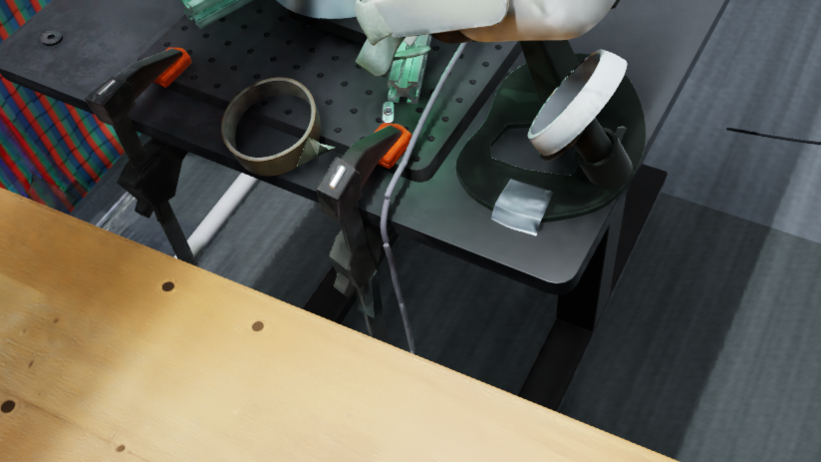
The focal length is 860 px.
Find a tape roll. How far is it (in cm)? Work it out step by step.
Pixel: (259, 89)
Edges: (228, 148), (315, 105)
Size in pixels = sqrt((315 - 228)^2 + (148 - 105)^2) = 97 px
Real size: about 8.0 cm
Depth = focal length * real size / size in pixels = 860 * 8.0 / 97 = 70.9 cm
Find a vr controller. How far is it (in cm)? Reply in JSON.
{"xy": [591, 84], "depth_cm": 58.2}
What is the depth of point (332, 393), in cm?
58.5
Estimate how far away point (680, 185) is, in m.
1.809
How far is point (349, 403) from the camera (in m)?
0.580
